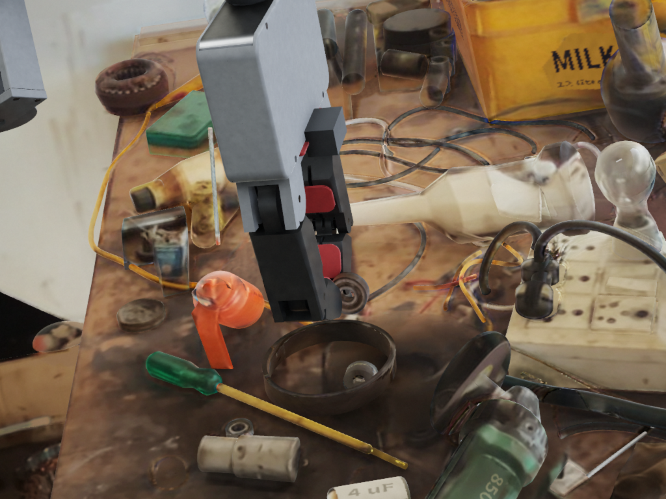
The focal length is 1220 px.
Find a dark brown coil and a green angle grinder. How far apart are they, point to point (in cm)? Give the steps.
Dark brown coil: pixel (140, 95), depth ≈ 166.3 cm
Green angle grinder: pixel (502, 431), depth ≈ 91.2 cm
Gap across the image ≈ 51.8 cm
Depth gap = 166.3 - 91.2 = 75.1 cm
Straight-line distance = √(gap across the image² + depth gap²) = √(51.8² + 75.1²) = 91.2 cm
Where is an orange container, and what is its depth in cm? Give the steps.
Pixel: (230, 302)
Opposite edges: (203, 347), (240, 278)
Size in the image = √((240 - 203)² + (347 - 278)²) = 78 px
Actual size ≈ 7.4 cm
Depth = focal length × actual size / size in the image = 1220 × 7.4 / 78 = 115.7 cm
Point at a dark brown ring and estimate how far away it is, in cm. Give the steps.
Pixel: (322, 404)
Opposite edges: (263, 376), (396, 359)
Size in the image = √((396 - 263)² + (376 - 359)²) = 134 px
Actual size ≈ 11.7 cm
Depth = focal length × actual size / size in the image = 1220 × 11.7 / 134 = 106.5 cm
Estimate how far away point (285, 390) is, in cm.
104.3
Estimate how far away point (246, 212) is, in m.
0.912
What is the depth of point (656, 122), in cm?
135.9
